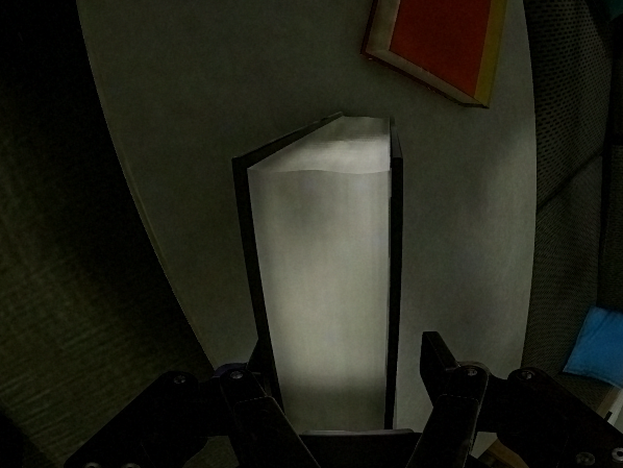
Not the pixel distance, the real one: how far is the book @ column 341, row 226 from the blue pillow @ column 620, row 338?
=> About 137.3 centimeters
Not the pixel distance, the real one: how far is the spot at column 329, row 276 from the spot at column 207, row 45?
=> About 22.1 centimeters
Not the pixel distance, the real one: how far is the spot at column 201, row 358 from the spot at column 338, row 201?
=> About 82.5 centimeters
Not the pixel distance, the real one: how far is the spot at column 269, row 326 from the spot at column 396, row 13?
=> About 28.8 centimeters
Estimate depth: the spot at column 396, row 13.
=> About 28.5 centimeters
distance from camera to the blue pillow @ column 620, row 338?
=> About 94.2 centimeters
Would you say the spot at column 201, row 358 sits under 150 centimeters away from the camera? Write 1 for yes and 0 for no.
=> 1
